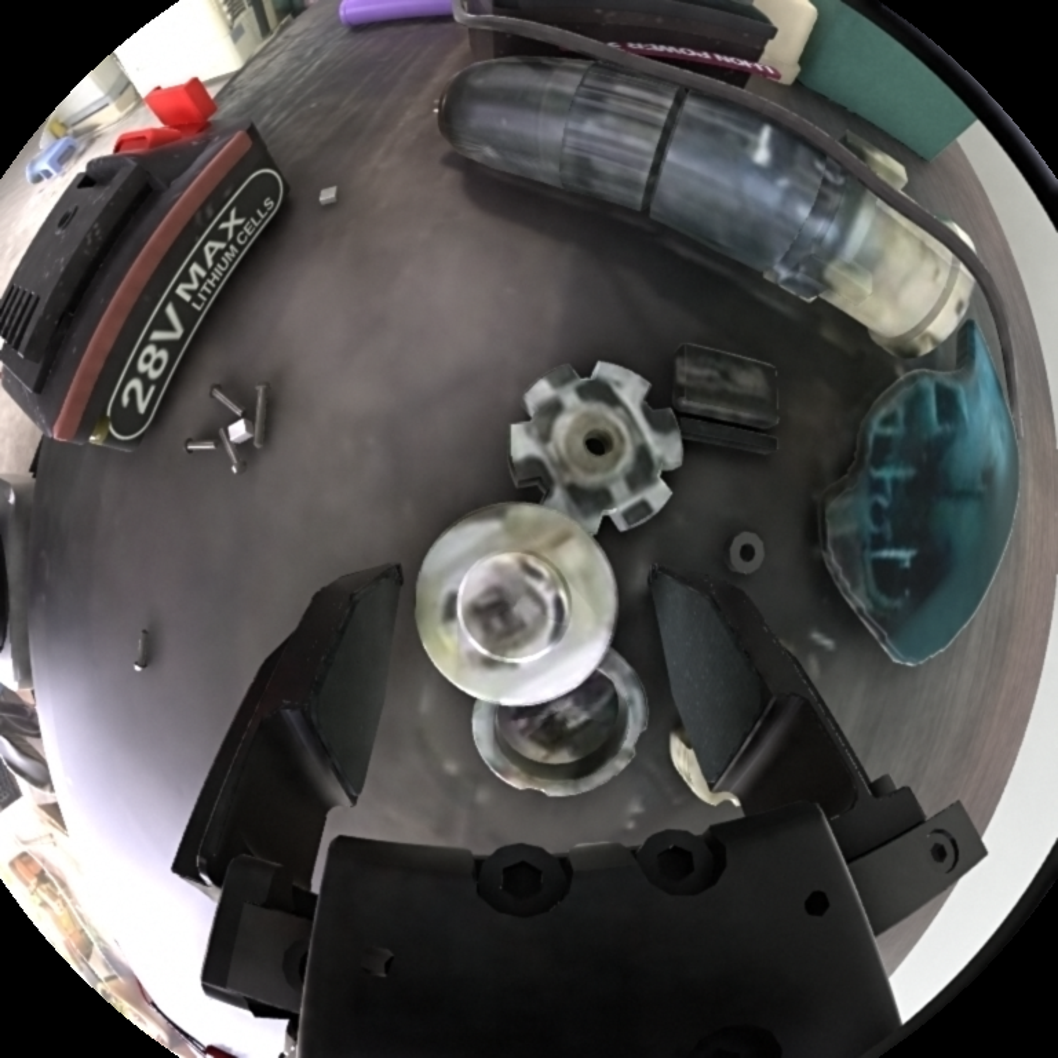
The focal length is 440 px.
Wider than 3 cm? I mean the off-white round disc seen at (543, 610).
Yes.
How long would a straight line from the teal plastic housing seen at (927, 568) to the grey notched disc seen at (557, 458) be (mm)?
109 mm.
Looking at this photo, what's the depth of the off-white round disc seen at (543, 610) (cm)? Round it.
9 cm.
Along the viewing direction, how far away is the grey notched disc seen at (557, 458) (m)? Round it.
0.10 m.
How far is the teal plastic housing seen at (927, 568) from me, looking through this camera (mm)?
86 mm.
